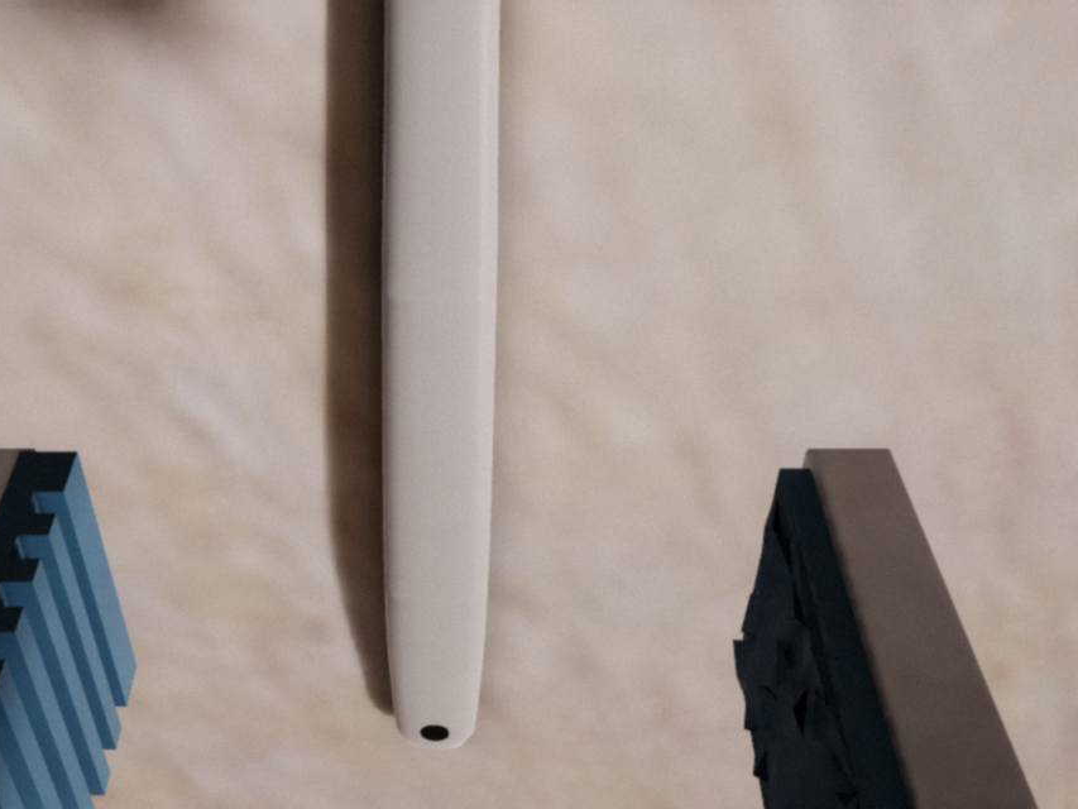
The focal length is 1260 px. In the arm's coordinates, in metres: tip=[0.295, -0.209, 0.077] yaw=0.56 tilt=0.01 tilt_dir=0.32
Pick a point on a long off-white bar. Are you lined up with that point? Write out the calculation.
Long off-white bar: pixel (450, 80)
Going straight down, the gripper lands at: (433, 241)
Error right in the image ≈ 0.002 m
Error up in the image ≈ 0.018 m
Image right, in the arm's axes = (cos(yaw), sin(yaw)) = (cos(0.56), sin(0.56)) = (0.847, 0.531)
Image up, in the arm's axes = (-sin(yaw), cos(yaw)) = (-0.531, 0.847)
Move = error right × image right + error up × image up = 0.002 × (0.847, 0.531) + 0.018 × (-0.531, 0.847) = (-0.008, 0.016) m
Goal = tip + move = (0.295, -0.209) + (-0.008, 0.016) = (0.287, -0.193) m
Length of the move = √((-0.008)² + 0.016²) = 0.018 m
Lined up (within 0.02 m)? 0.018 < 0.02, so yes
